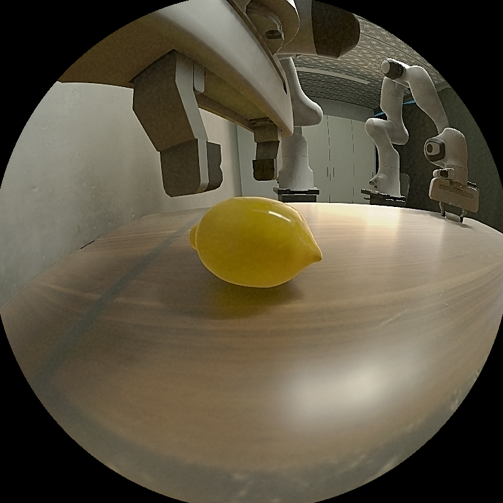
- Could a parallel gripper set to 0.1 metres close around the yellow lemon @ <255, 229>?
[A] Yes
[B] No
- [A] Yes
